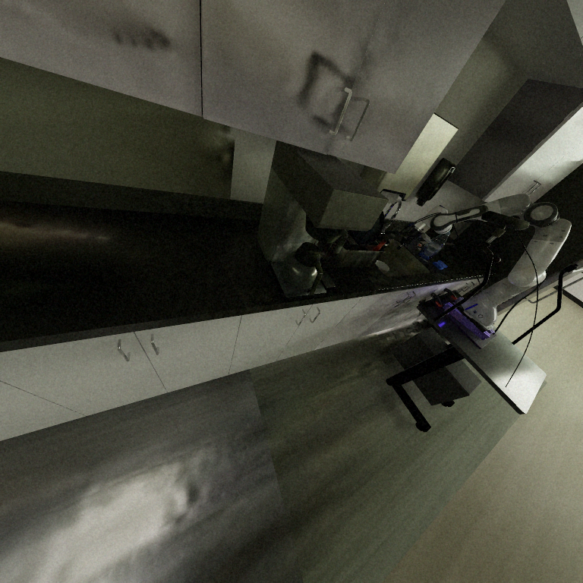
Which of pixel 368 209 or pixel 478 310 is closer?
pixel 368 209

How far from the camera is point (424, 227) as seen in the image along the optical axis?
4.323ft

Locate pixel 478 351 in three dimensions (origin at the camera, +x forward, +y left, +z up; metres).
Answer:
(1.172, -1.136, -0.362)

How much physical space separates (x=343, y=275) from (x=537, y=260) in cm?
100.0

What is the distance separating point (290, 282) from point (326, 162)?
442 millimetres

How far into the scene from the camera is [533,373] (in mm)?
1193

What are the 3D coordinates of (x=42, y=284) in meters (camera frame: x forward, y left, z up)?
(0.555, 0.714, 0.021)

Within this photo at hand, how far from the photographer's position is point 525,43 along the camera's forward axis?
836 mm

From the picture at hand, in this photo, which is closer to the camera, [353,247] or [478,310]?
[353,247]

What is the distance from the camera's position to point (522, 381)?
3.657ft

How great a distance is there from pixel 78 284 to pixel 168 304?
255mm

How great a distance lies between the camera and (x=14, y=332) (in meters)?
0.47

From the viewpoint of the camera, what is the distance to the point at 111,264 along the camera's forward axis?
662mm

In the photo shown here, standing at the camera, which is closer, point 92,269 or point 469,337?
point 92,269

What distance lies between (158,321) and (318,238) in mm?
574

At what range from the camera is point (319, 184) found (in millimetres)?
524

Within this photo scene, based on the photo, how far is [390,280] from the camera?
3.805 ft

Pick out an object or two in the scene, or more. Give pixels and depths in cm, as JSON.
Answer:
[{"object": "cabinet door", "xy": [567, 141], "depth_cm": 112.9}]
